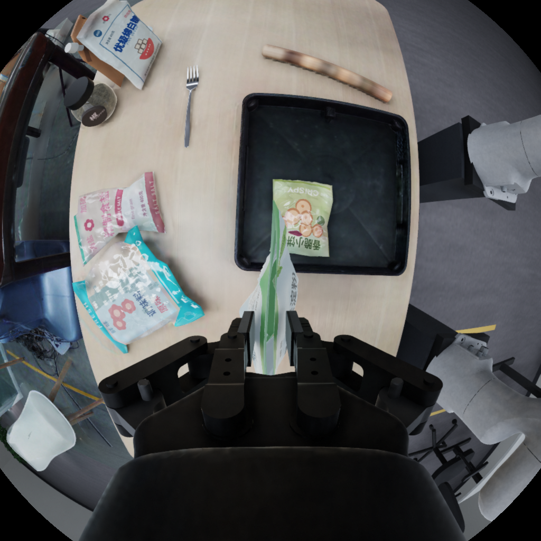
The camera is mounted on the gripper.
### the depth at the white sugar bag at <136, 57>? Use a full sentence.
Looking through the camera, the white sugar bag at <136, 57> is about 22.9 cm away.

### Is the spot at <115, 360> farther from the camera than the spot at <156, 313>, or is it the other way around? Use a full sentence.
Out of the spot at <115, 360> and the spot at <156, 313>, the one further from the camera is the spot at <115, 360>.

### At what distance from the camera does the silver fork at <194, 83> appear? Use a full sentence.
Relative to the camera, the silver fork at <194, 83> sits at a depth of 30.4 cm.

### Is the glass jar at <104, 101> out past 16 cm from the camera?
Yes.

